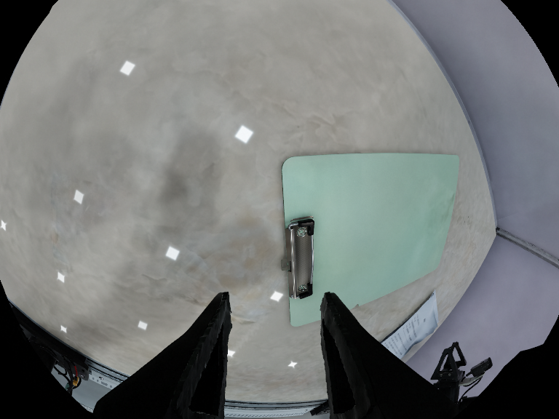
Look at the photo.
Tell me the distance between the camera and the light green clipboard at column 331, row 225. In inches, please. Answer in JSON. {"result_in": 8.6}
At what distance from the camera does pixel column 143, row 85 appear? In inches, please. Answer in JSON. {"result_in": 5.2}
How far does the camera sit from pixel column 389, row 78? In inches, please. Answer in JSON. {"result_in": 7.3}
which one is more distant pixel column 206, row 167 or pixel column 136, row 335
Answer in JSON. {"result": "pixel column 136, row 335"}
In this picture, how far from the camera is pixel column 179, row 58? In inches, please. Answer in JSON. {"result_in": 5.2}
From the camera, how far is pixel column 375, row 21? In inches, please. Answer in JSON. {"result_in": 6.2}
